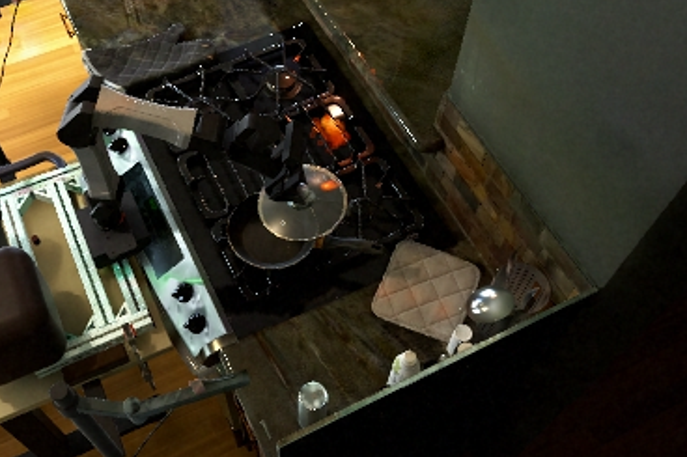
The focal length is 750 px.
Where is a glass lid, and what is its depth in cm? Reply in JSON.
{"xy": [320, 222], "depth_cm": 156.1}
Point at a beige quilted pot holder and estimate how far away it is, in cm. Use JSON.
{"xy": [413, 303], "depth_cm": 164.7}
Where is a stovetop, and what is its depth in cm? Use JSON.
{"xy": [368, 146], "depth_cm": 184.3}
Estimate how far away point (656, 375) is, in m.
2.523
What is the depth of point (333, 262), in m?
1.675
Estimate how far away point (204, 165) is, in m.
1.848
